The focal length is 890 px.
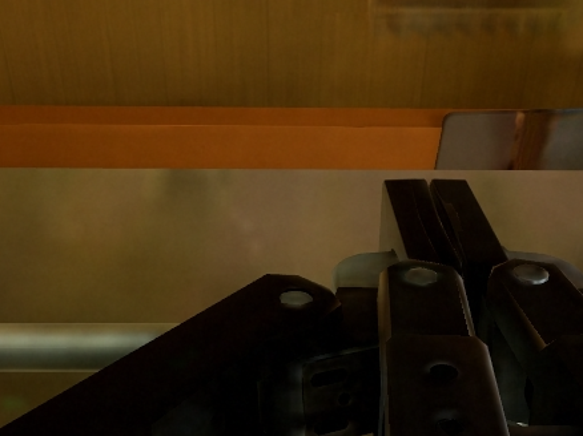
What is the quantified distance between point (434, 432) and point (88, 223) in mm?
150

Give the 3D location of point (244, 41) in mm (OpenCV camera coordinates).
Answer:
(-51, -190, 965)

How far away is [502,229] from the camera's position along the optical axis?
0.732 feet

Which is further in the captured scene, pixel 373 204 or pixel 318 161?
pixel 318 161

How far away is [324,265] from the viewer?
8.29 inches

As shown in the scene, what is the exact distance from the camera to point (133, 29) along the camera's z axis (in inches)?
37.54

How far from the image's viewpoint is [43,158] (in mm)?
737

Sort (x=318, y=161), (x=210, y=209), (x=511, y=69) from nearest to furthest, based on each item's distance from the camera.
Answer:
(x=210, y=209), (x=318, y=161), (x=511, y=69)

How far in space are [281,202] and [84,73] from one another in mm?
802

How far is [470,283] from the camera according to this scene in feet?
0.441

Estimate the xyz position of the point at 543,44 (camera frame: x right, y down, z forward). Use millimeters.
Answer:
(274, -189, 976)

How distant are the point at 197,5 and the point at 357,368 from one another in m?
0.861

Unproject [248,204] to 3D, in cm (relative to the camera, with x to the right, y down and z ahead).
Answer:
(-1.1, -0.4, 22.9)

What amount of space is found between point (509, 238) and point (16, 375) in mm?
119

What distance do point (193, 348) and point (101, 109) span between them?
2.145 feet

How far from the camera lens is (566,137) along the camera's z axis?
0.732 meters

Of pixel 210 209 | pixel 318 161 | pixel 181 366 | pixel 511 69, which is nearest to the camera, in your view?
pixel 181 366

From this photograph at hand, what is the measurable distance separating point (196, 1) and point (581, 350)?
2.883ft

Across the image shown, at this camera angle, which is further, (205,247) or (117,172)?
(117,172)

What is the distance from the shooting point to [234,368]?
0.349ft

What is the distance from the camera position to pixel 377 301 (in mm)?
127

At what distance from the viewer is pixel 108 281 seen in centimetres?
20.4
